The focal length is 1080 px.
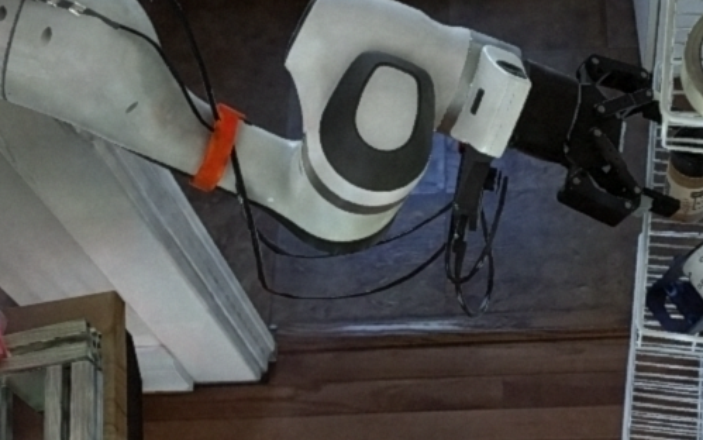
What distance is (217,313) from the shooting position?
163.5cm

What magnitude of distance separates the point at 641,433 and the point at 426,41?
3.362 ft

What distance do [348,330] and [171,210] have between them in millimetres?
518

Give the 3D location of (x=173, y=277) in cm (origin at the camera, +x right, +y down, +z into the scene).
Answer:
(-24.3, 8.0, 152.2)

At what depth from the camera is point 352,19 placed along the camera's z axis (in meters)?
0.85

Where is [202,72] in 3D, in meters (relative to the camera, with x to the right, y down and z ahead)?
(-0.118, -0.117, 0.893)

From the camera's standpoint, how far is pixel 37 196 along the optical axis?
1383mm

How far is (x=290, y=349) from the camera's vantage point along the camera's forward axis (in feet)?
6.09

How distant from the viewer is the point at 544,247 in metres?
1.86

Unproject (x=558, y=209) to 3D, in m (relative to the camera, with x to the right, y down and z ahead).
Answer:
(0.366, -0.019, 1.896)

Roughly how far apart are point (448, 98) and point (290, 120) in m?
1.25

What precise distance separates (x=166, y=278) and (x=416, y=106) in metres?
0.79

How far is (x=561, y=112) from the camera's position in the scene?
34.47 inches

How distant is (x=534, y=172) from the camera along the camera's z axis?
6.366ft

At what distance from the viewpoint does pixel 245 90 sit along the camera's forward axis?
2.14 m

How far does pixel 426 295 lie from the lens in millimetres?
1860
